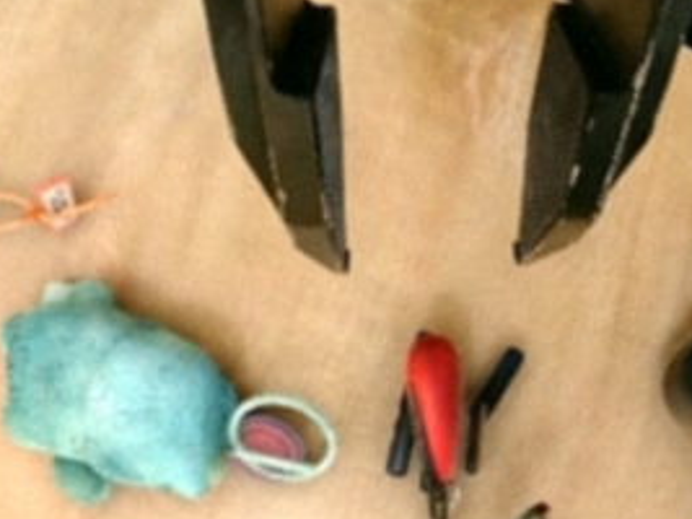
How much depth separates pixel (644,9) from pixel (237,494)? 15.8 cm.
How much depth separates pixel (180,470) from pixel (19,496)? 3.8 cm.
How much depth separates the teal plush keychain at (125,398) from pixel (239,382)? 3.5 cm.
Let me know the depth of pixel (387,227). 22.7 cm.
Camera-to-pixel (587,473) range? 20.9 cm.
